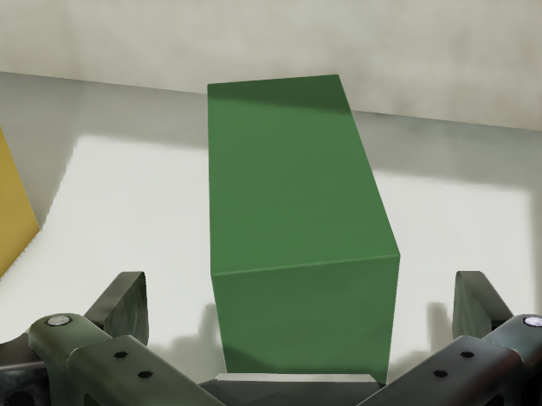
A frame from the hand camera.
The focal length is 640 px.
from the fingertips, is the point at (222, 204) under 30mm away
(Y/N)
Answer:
N
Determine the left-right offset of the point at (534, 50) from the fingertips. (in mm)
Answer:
130mm to the right
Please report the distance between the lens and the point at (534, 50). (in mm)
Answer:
around 370mm
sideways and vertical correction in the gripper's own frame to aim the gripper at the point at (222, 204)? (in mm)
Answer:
28mm to the left, 19mm up
